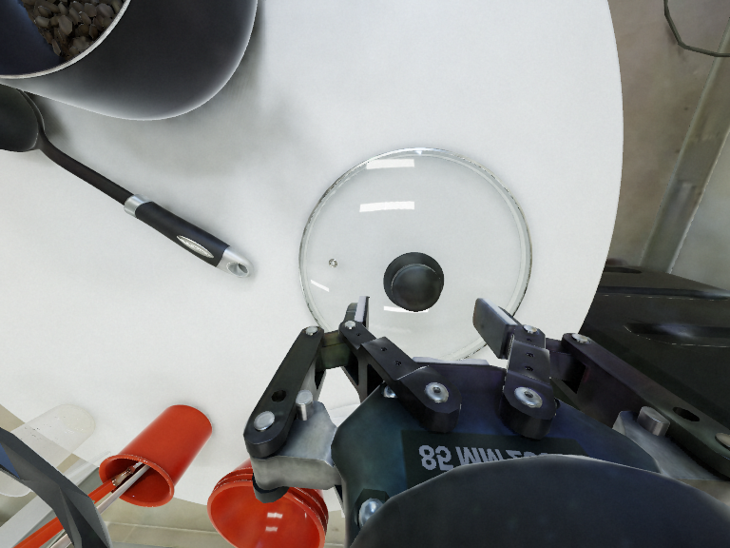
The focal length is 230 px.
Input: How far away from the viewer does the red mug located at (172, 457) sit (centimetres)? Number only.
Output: 28.8
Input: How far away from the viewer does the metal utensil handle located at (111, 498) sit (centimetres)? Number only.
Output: 28.3
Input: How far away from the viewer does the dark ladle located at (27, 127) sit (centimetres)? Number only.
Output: 23.6
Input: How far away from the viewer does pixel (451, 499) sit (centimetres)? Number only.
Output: 3.4
